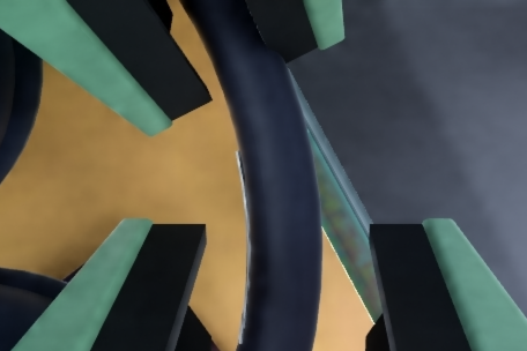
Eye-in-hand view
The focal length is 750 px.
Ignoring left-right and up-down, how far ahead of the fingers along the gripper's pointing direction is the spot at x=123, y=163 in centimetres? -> roughly 10.4 cm
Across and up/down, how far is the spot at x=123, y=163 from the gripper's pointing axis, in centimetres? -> left 4.8 cm / down 1.3 cm
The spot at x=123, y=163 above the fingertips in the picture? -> yep
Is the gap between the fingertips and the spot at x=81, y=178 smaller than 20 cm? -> yep
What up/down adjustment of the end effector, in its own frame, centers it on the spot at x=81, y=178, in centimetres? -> down 1.7 cm
